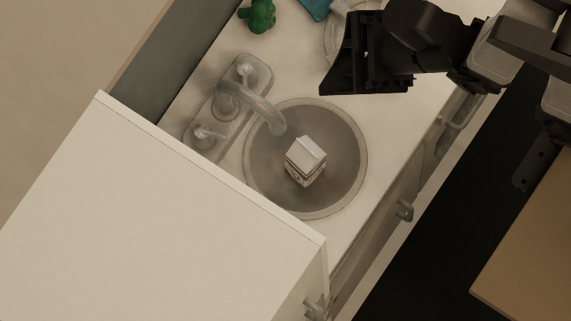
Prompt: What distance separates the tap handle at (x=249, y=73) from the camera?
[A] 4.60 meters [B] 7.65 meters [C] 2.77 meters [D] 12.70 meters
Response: [C]

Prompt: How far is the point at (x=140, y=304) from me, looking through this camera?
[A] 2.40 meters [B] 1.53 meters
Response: [A]

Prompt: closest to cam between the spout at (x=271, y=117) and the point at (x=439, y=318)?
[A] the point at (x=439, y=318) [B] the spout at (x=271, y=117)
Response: [B]

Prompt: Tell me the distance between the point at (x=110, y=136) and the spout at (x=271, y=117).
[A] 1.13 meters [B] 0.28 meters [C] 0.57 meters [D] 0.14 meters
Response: [B]

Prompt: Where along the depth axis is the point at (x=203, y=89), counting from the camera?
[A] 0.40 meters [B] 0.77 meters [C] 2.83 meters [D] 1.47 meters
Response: [C]

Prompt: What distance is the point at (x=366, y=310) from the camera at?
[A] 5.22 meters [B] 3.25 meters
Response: [B]

